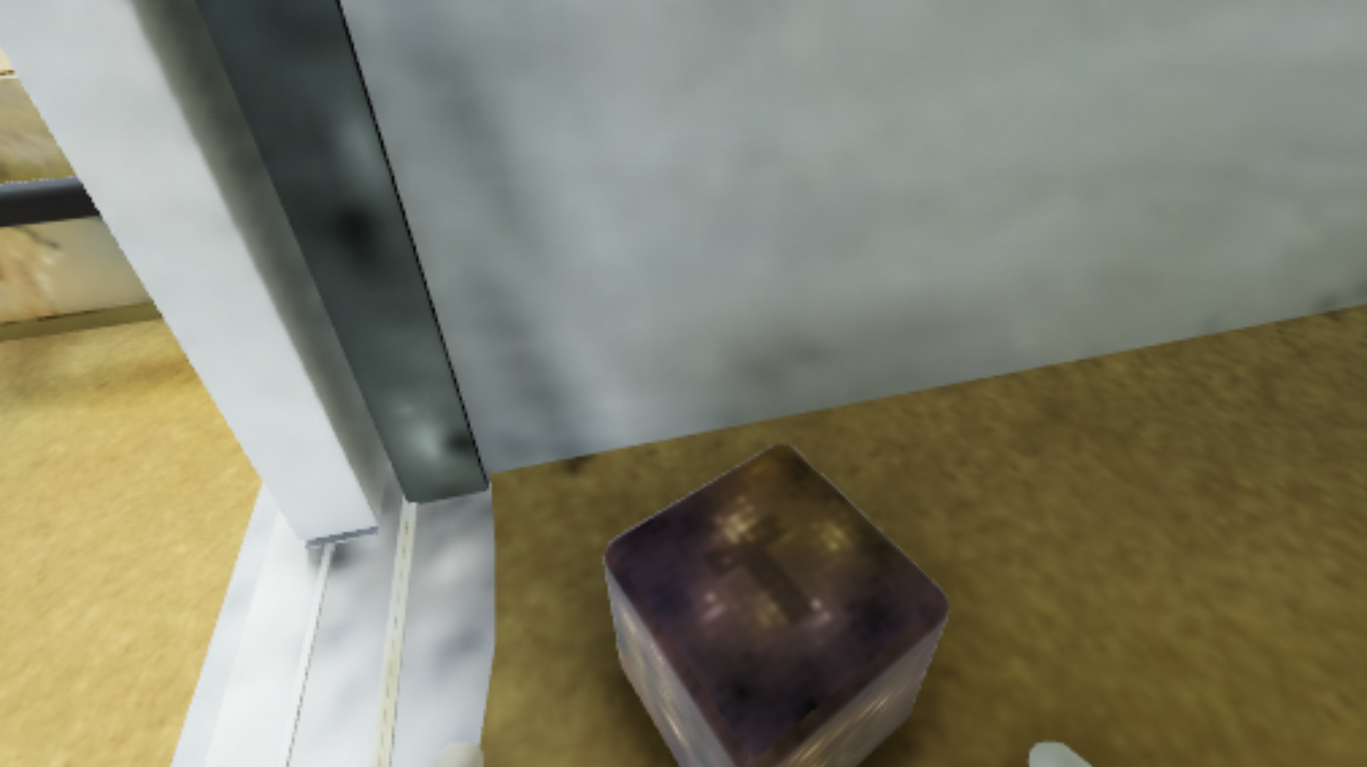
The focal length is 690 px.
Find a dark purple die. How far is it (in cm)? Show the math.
Position in the image: (776, 568)
Opposite edges: (699, 488), (859, 761)
Apparent span = sqrt((859 - 699)^2 + (761 - 488)^2) = 316 px
True span ≈ 4.5 cm
Depth = focal length * true span / apparent span = 690 * 4.5 / 316 = 9.8 cm
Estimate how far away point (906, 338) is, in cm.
16.3
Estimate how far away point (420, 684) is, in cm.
12.2
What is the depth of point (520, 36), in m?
0.103
